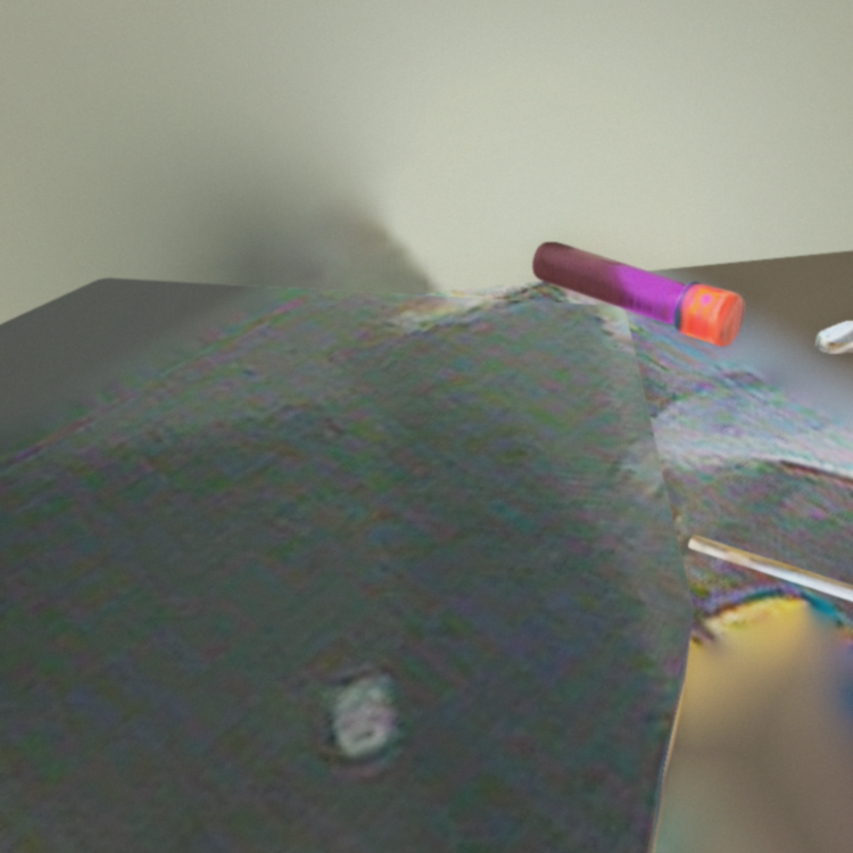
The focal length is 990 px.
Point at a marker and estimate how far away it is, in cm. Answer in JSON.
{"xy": [612, 279], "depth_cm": 38.6}
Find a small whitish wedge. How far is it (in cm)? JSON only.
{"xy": [850, 340], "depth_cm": 37.2}
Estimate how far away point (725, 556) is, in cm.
30.2
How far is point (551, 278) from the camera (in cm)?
40.1
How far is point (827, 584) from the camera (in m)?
0.293
